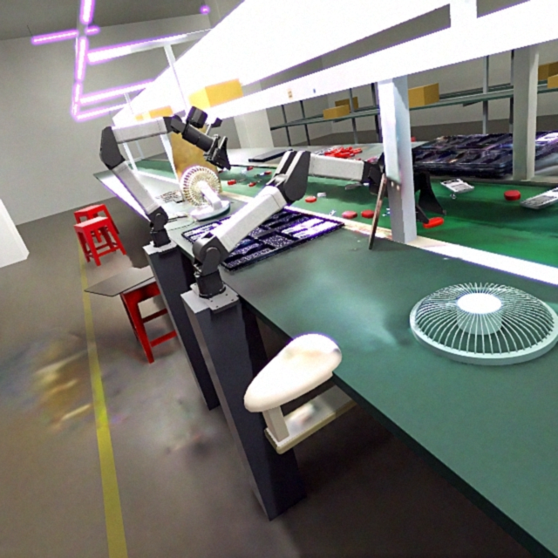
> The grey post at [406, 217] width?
About 0.06 metres.
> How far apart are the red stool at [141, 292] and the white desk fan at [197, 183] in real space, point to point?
Close to 0.75 metres.
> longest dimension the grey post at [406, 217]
About 0.38 metres, I think.
